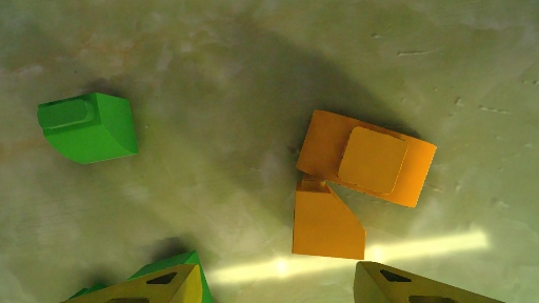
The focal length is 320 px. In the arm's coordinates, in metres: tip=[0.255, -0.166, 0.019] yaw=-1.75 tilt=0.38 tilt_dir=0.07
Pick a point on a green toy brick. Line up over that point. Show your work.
Green toy brick: at (92, 115)
Spot straight below the gripper: (289, 212)
Offset right in the image ≈ -0.093 m
Offset up in the image ≈ 0.053 m
Image right, in the arm's axes = (cos(yaw), sin(yaw)) = (cos(-1.75), sin(-1.75)) = (-0.178, -0.984)
Image up, in the arm's axes = (-sin(yaw), cos(yaw)) = (0.984, -0.178)
Move = offset right × image right + offset up × image up = -0.093 × (-0.178, -0.984) + 0.053 × (0.984, -0.178) = (0.069, 0.082) m
Target = tip + move = (0.255, -0.166) + (0.069, 0.082) = (0.324, -0.084) m
Length of the move = √(0.069² + 0.082²) = 0.107 m
Lined up already (within 0.02 m)? 0.107 ≥ 0.02, so no
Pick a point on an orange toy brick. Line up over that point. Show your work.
Orange toy brick: at (337, 229)
Spot straight below the gripper: (289, 212)
Offset right in the image ≈ 0.022 m
Offset up in the image ≈ 0.001 m
Image right, in the arm's axes = (cos(yaw), sin(yaw)) = (cos(-1.75), sin(-1.75)) = (-0.178, -0.984)
Image up, in the arm's axes = (-sin(yaw), cos(yaw)) = (0.984, -0.178)
Move = offset right × image right + offset up × image up = 0.022 × (-0.178, -0.984) + 0.001 × (0.984, -0.178) = (-0.003, -0.022) m
Target = tip + move = (0.255, -0.166) + (-0.003, -0.022) = (0.252, -0.188) m
Length of the move = √((-0.003)² + (-0.022)²) = 0.022 m
Lined up already (within 0.02 m)? 0.022 ≥ 0.02, so no
